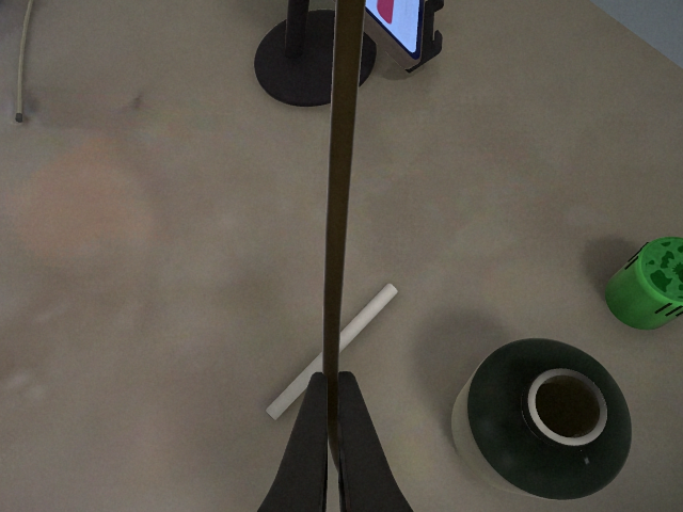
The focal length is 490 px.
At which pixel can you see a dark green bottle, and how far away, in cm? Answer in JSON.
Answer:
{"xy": [529, 399], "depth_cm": 16.9}

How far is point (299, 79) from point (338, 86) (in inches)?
12.83

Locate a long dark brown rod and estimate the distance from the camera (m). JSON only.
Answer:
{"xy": [332, 271], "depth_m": 0.086}

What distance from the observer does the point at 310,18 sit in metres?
0.394

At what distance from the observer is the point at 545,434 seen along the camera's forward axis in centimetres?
16.5

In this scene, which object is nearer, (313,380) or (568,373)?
(313,380)

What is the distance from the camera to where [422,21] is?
0.348 m

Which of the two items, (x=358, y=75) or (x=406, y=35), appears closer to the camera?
(x=358, y=75)

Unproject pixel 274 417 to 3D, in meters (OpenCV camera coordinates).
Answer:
(-0.038, 0.091, 0.272)

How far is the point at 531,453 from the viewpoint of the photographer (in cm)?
17.8

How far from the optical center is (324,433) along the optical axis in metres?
0.089

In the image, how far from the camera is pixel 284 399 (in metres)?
0.274

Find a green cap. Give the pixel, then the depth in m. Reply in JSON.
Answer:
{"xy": [636, 301], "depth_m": 0.253}

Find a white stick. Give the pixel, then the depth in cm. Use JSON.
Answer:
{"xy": [353, 325], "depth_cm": 28.6}

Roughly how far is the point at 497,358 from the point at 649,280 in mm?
102

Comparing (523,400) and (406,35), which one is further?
(406,35)

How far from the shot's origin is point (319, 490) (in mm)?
77

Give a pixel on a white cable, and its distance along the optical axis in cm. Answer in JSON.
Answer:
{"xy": [19, 74], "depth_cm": 41.6}

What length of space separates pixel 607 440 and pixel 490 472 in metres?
0.045

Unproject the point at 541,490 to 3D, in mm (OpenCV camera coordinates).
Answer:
(72, 84, 177)

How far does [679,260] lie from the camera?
0.242 m

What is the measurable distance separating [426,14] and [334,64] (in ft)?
1.093
